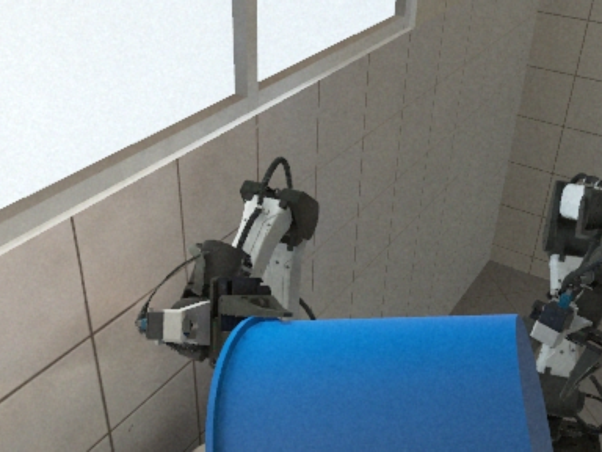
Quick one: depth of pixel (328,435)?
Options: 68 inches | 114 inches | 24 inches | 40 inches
24 inches
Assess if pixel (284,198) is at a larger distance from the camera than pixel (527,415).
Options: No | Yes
Yes
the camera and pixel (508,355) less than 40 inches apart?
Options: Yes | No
Yes
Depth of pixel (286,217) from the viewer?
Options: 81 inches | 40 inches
40 inches
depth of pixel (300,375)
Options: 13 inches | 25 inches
25 inches
